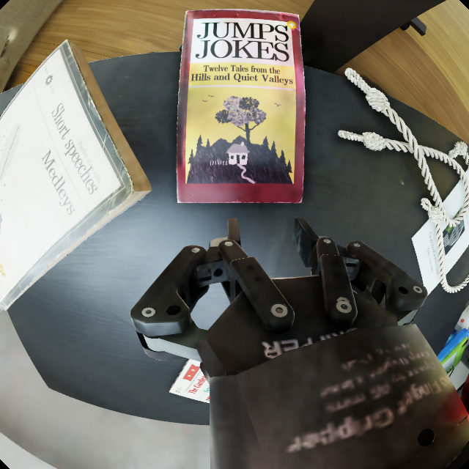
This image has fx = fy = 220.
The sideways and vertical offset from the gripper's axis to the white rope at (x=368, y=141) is 4.1 in right and 2.9 in up.
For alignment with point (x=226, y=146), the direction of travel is left.
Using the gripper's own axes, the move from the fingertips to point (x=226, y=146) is 1.1 in left, 2.4 in up and 1.1 in forward.
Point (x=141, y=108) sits 6.0 in from the gripper's fingertips.
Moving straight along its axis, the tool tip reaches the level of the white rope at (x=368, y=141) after 1.2 in.
